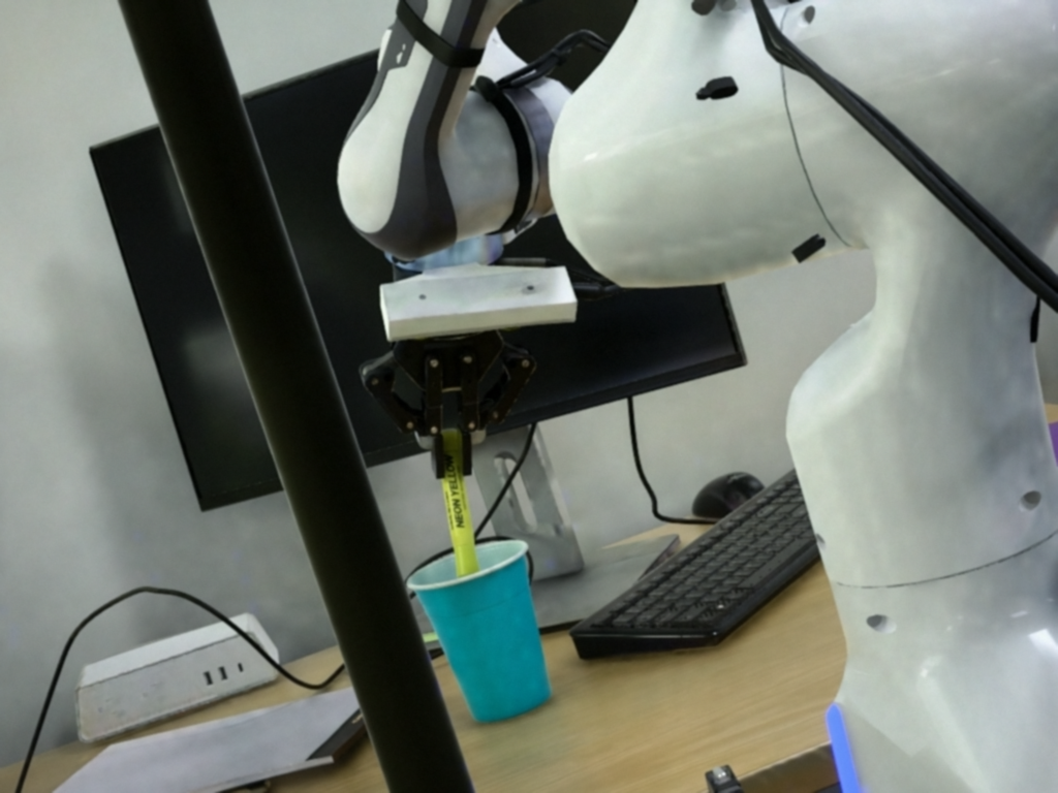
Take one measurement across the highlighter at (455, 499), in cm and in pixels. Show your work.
Real size ≈ 9.1 cm
Edge pixels: (444, 429), (463, 545)
Size in pixels = √((463 − 444)² + (545 − 429)²) = 118 px
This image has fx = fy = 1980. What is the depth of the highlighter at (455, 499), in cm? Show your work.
Distance = focal length × real size ÷ size in pixels = 1980 × 9.1 ÷ 118 = 152.7 cm
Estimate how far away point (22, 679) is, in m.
1.905
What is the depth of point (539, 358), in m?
1.713
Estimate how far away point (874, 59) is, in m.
0.794
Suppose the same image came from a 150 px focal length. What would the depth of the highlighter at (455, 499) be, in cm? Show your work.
Distance = focal length × real size ÷ size in pixels = 150 × 9.1 ÷ 118 = 11.6 cm
